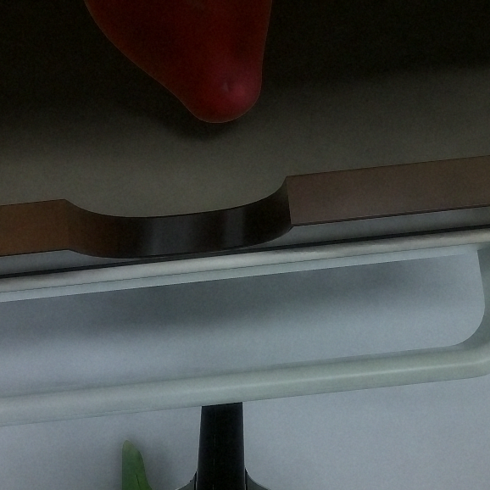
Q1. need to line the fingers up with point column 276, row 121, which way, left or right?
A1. right

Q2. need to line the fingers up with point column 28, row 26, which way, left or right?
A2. left

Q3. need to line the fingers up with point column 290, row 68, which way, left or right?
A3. right

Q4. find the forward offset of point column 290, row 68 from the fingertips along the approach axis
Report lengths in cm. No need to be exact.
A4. 9 cm

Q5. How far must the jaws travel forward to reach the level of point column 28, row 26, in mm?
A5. 99 mm

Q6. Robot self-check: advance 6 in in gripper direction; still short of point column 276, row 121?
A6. no

